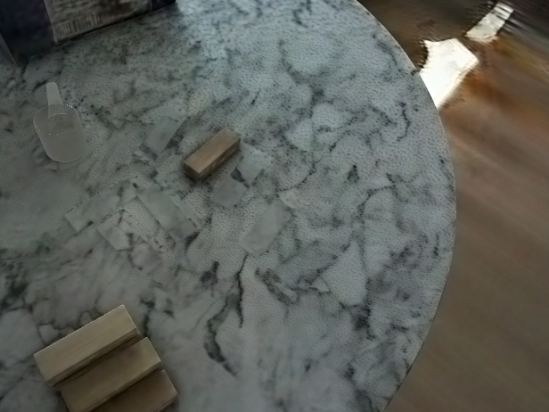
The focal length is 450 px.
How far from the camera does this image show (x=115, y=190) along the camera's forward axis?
0.494 m

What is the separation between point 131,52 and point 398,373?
0.527m

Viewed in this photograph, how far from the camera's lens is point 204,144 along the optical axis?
1.799ft

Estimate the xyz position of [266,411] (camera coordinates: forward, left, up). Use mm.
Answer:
(396, 7, -179)

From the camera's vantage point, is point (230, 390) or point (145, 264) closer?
point (230, 390)

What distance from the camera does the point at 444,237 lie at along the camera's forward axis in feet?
1.722

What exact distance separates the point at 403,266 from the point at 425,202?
3.85 inches

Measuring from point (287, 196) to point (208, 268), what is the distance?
0.424 ft

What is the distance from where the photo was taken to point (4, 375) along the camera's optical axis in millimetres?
380

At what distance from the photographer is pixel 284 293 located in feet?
1.502

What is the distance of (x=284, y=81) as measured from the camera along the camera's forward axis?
0.632 metres

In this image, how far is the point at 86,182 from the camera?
494 millimetres

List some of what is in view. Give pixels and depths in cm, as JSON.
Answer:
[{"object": "cloudy scoop", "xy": [53, 119], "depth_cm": 50.0}, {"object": "wooden block", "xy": [79, 355], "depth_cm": 35.3}]

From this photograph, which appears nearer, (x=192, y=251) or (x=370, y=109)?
(x=192, y=251)

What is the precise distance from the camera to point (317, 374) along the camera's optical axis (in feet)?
1.377

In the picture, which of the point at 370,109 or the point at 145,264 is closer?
the point at 145,264

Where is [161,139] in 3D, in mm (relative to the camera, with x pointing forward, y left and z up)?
(542, 138, 82)

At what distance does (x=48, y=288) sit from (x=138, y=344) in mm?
117
